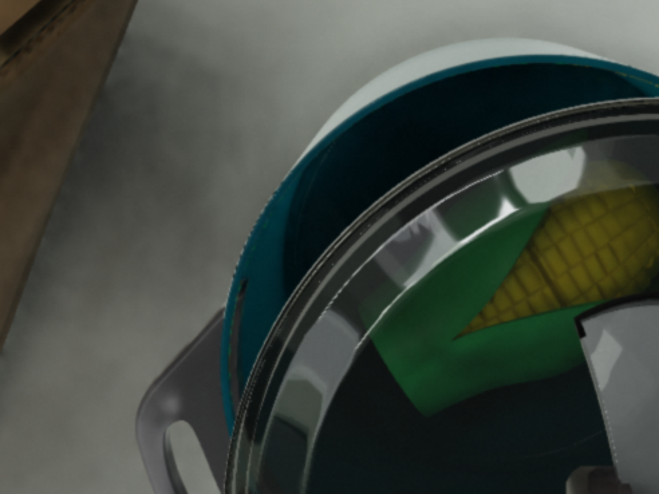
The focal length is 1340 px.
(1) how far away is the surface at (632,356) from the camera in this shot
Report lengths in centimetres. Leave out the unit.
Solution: 16
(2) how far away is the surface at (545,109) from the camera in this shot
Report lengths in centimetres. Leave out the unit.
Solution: 31
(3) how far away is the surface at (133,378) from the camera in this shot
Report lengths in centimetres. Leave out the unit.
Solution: 33
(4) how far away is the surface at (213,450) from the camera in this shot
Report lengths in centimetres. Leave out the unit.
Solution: 25
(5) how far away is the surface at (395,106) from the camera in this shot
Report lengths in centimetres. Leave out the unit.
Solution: 31
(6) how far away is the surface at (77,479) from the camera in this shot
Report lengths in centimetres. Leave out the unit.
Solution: 34
